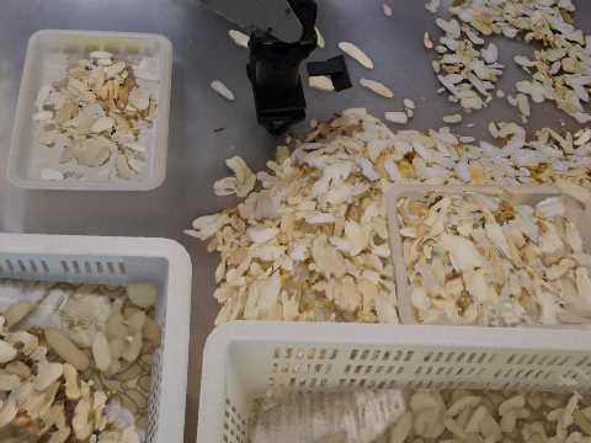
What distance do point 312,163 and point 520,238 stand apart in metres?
0.290

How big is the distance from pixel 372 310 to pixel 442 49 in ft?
1.685

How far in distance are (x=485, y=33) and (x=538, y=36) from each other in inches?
3.54

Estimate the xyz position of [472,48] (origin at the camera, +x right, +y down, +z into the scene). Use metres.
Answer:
(0.291, -0.284, 1.108)

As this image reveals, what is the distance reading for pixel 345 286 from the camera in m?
0.811

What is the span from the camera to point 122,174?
0.945 m

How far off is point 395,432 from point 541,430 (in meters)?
0.171

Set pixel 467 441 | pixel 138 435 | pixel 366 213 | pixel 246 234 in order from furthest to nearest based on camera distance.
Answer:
pixel 246 234 > pixel 366 213 > pixel 467 441 > pixel 138 435

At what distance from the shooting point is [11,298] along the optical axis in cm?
71.9

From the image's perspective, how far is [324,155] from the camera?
0.926 m

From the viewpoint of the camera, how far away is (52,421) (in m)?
0.664

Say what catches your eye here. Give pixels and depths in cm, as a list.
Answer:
- plastic tray (48,44): 101.9 cm
- white plastic basket (156,254): 70.4 cm

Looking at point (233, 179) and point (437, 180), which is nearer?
point (437, 180)

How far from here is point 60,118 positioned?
0.960m

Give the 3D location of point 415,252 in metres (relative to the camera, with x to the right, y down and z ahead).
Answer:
(0.141, 0.037, 0.794)

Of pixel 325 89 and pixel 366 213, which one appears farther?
pixel 325 89

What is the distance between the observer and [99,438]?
0.687 metres

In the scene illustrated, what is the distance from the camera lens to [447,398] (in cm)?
77.9
